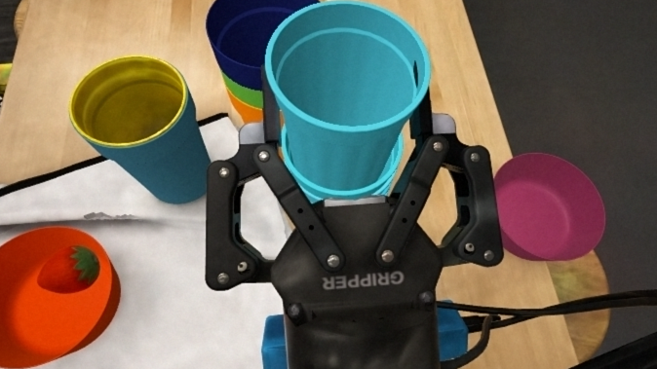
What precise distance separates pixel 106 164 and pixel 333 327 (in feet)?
1.236

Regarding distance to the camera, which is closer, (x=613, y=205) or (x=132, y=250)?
(x=132, y=250)

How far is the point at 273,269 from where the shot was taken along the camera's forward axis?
0.656 feet

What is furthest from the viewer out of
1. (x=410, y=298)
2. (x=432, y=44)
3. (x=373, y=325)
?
(x=432, y=44)

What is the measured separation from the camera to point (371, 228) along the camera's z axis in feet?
0.657

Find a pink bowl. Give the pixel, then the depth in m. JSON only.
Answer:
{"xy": [560, 198], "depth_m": 0.467}

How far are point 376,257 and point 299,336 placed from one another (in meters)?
0.048

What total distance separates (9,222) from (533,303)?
0.528m

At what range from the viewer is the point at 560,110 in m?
1.734

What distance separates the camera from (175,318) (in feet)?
1.368

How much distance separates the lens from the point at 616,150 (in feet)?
5.446

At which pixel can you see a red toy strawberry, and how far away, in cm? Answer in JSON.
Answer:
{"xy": [72, 276], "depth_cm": 39.1}

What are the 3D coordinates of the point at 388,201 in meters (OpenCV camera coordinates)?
(0.029, 0.008, 0.203)

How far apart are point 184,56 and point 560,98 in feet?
5.587

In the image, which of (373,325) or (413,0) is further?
(413,0)

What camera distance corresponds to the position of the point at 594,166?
5.341 feet

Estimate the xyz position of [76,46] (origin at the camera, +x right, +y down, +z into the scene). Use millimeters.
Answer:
(-315, -174, 556)

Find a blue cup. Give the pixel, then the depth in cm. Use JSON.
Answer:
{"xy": [152, 166], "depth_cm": 36.2}

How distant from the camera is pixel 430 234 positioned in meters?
0.457

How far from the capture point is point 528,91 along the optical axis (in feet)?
5.812
